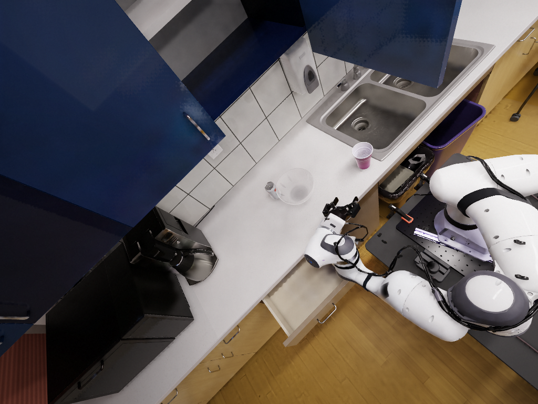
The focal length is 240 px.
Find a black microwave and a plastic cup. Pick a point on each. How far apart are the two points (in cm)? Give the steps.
Black microwave: pixel (127, 294), depth ≈ 98.1 cm
Plastic cup: pixel (363, 162), depth ≈ 109.8 cm
Gap in the image plane ≈ 117.5 cm
Depth gap = 109.8 − 98.1 = 11.7 cm
Distance = √(gap in the image plane² + depth gap²) = √(117.5² + 11.7²) = 118.1 cm
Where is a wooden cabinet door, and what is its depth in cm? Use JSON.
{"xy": [199, 390], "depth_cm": 142.8}
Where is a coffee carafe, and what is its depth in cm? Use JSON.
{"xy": [188, 263], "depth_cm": 113.3}
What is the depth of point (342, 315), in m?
1.68
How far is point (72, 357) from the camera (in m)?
0.95
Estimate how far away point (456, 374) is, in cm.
133.3
